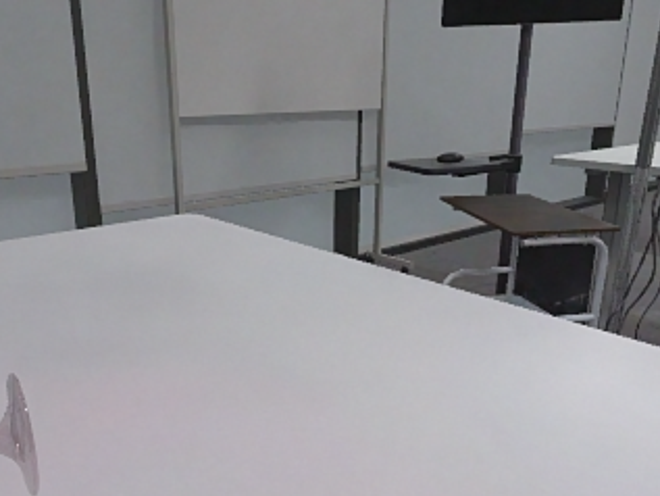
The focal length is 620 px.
The surface at [652, 134] is farther from the camera than the surface at [579, 328] by one hundred seventeen centimetres.
Measured from the camera, the closer of the surface at [238, 488] and the surface at [398, 424] is the surface at [238, 488].
From the look of it, the surface at [307, 271] is eighty-two centimetres from the camera.
The camera's distance to the surface at [321, 392] comes out to fifty centimetres.
Relative to the camera, the surface at [180, 282] sits at a depth of seventy-seven centimetres.
